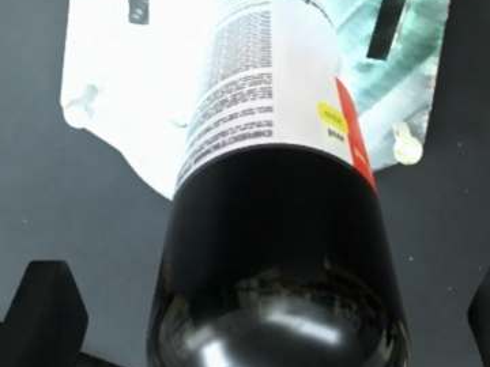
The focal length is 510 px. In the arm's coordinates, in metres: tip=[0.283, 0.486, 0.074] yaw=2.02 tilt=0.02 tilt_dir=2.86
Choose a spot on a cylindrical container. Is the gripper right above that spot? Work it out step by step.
Cylindrical container: at (247, 90)
Where the gripper would land: (273, 15)
Gap right in the image ≈ -0.008 m
Gap up in the image ≈ 0.022 m (measured in the arm's xy plane; from this camera angle, the point appears below the landing spot)
Image right, in the arm's axes = (cos(yaw), sin(yaw)) = (cos(2.02), sin(2.02)) = (-0.434, 0.901)
Image up, in the arm's axes = (-sin(yaw), cos(yaw)) = (-0.901, -0.434)
Move = gap right × image right + gap up × image up = -0.008 × (-0.434, 0.901) + 0.022 × (-0.901, -0.434) = (-0.016, -0.017) m
New position = tip + move = (0.283, 0.486) + (-0.016, -0.017) = (0.267, 0.469) m
Length of the move = √((-0.016)² + (-0.017)²) = 0.023 m
Lined up (within 0.02 m)? 0.023 ≥ 0.02, so no
